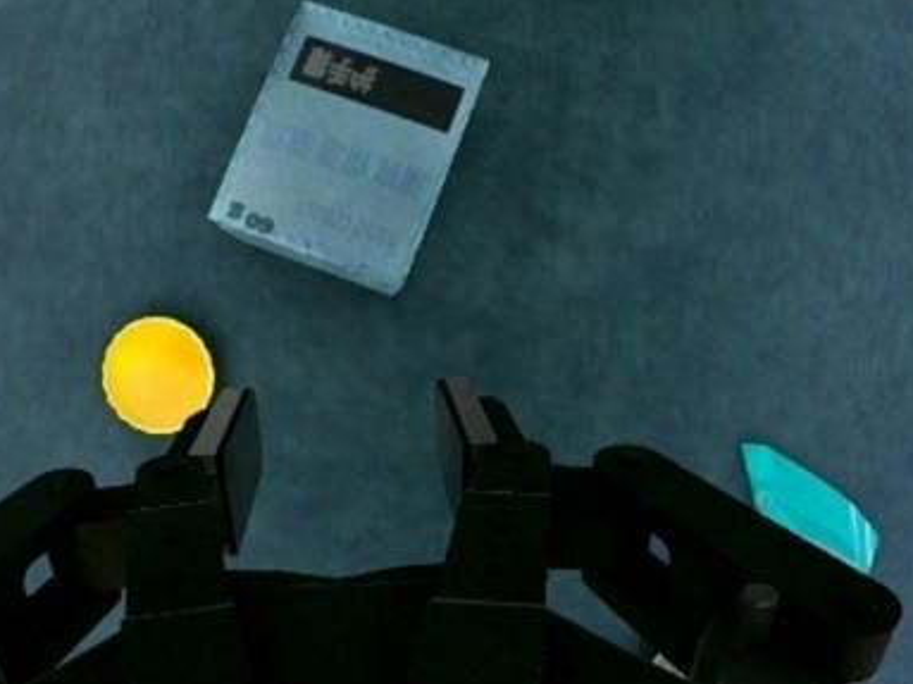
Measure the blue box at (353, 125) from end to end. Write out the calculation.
Physical size: about 8.7 cm
Opposite edges: (301, 261), (392, 28)
Size in pixels = sqrt((392 - 301)^2 + (261 - 28)^2) = 250 px
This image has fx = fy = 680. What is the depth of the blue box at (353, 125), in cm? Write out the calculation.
Depth = focal length * physical size / size in pixels = 680 * 8.7 / 250 = 23.7 cm
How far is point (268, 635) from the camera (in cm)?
6.9
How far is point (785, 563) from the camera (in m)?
0.070
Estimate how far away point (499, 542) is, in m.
0.076
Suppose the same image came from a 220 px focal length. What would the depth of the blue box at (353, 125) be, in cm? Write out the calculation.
Depth = focal length * physical size / size in pixels = 220 * 8.7 / 250 = 7.7 cm
